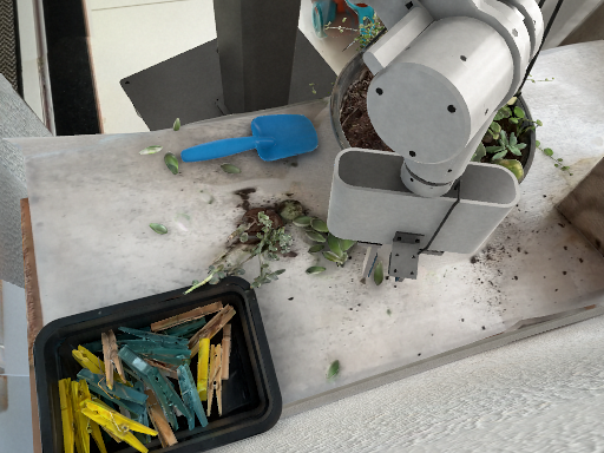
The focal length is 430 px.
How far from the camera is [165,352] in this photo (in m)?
0.477

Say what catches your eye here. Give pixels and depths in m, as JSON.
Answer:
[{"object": "yellow clothes peg", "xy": [106, 415], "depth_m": 0.433}, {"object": "blue plastic trowel", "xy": [278, 140], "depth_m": 0.621}, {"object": "teal clothes peg", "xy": [188, 396], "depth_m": 0.469}, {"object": "uprooted succulent", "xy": [263, 216], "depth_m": 0.489}]

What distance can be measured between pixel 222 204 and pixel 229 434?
283 mm

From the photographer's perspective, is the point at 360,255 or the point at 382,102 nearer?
the point at 382,102

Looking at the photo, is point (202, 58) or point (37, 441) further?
point (202, 58)

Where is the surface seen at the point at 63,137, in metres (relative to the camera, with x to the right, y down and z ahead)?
(-0.335, -0.125, 0.602)

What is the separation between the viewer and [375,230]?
421mm

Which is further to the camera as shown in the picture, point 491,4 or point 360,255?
point 360,255

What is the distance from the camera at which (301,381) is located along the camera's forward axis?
513mm

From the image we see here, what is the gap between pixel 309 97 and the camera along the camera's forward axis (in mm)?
1280

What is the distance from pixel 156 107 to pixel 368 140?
34.33 inches

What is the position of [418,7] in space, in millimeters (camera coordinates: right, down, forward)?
(63, -119, 234)

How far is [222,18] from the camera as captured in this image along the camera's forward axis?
901 millimetres

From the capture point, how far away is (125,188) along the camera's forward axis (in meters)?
0.570

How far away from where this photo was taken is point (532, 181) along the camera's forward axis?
646 mm

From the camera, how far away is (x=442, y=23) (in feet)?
0.746

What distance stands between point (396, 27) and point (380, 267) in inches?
15.03

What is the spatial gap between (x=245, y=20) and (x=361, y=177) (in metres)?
0.588
